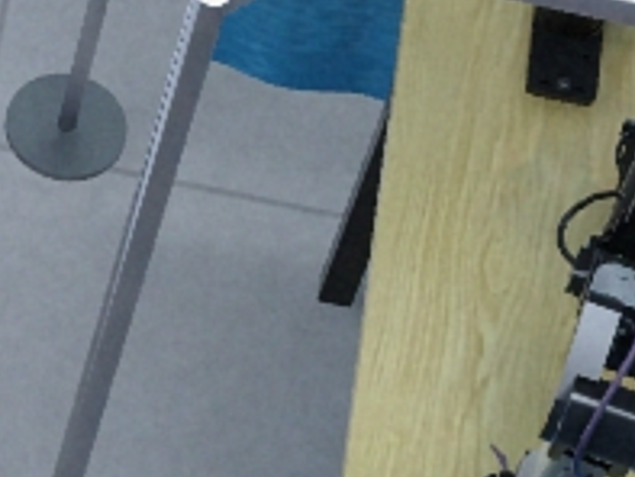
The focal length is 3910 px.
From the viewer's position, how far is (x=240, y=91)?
4571 millimetres

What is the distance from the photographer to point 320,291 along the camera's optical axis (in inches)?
174.20

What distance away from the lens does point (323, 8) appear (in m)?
4.103

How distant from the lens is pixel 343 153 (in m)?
4.555

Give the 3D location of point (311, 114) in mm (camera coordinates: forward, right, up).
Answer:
(4574, -7, 145)

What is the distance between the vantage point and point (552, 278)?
3629 millimetres

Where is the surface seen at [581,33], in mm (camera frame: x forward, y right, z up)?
(3747, 254, 197)

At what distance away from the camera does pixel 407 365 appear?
355.0cm

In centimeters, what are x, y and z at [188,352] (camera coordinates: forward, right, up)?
(437.6, -14.4, -12.8)

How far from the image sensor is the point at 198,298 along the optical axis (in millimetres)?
4415

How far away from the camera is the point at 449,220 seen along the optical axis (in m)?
3.641

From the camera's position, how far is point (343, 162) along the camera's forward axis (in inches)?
179.04
